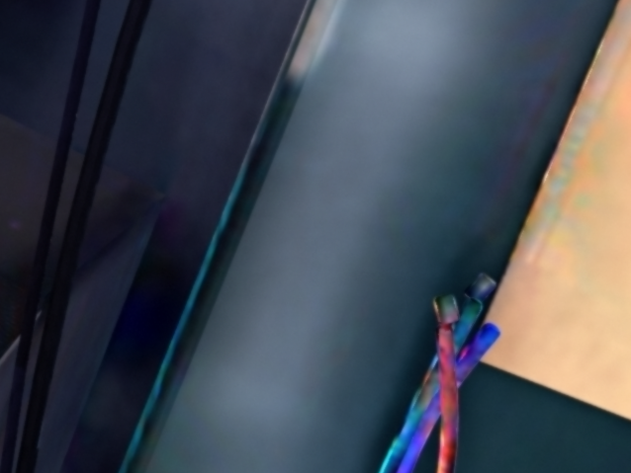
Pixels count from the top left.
Comparing the cable located at (57, 300) and the spot at (258, 367), the smaller distance from the camera belongs to the spot at (258, 367).
From the lens, the spot at (379, 458) is about 251 millimeters away.
From the viewpoint of this photo, the spot at (393, 457) is 228 millimeters away.
In the real scene, the spot at (316, 85) and the cable located at (57, 300) are separated by 112 millimeters, point to point.
In this image, the depth of the spot at (316, 85) is roughly 234 millimeters.
